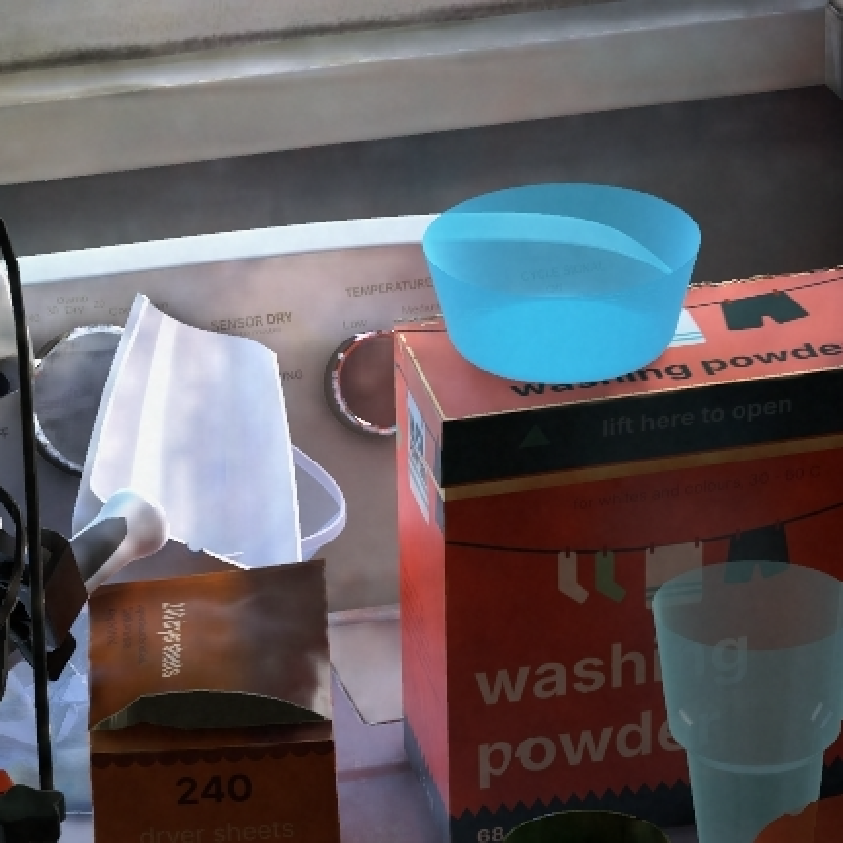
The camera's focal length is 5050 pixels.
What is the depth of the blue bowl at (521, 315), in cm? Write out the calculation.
Real span: about 10.9 cm
Edges: (433, 283), (688, 283)
Span in pixels = 688 - 433 = 255 px
Depth = focal length * real span / span in pixels = 5050 * 10.9 / 255 = 215.9 cm
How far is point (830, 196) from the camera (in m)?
2.780
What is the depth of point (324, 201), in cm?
271.7
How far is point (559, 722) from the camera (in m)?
2.207
